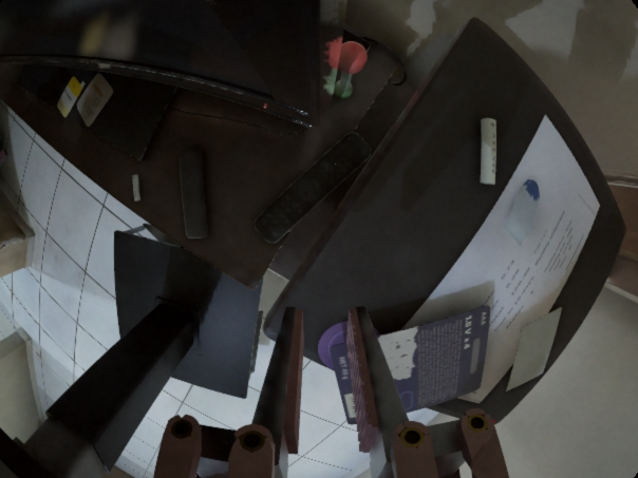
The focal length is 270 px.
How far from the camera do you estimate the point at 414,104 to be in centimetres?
14.9

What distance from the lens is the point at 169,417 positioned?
1349 millimetres

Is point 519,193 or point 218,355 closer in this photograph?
point 519,193

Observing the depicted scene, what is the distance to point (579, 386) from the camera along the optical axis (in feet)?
2.065

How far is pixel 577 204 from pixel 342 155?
11.28 inches

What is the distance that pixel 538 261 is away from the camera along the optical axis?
6.65 inches

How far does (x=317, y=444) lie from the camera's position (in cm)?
138.9

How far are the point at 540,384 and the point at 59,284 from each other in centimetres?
268.0

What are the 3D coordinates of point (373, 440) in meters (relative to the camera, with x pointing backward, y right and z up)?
(-0.063, 0.016, -0.058)

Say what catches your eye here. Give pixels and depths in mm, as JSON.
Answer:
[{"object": "blank rectangular card", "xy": [532, 354], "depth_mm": 188}, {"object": "long black remote", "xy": [315, 183], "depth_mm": 362}, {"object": "white battery", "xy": [487, 170], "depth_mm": 147}, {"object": "white paper", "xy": [564, 228], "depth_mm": 164}, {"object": "dark grey rounded bar", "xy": [193, 173], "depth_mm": 359}]

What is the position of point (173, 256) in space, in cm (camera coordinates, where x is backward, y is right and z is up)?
(-78.9, -46.5, -5.7)

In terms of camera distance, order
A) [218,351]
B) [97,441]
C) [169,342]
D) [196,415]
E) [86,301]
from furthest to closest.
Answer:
[196,415] > [86,301] > [218,351] > [169,342] > [97,441]

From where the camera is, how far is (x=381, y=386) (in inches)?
2.83

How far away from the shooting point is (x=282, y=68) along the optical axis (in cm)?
13.6

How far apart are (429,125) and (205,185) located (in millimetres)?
332

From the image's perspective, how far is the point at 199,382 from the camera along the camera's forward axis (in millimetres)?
897

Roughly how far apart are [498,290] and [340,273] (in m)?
0.122

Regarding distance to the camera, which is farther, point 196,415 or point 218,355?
point 196,415
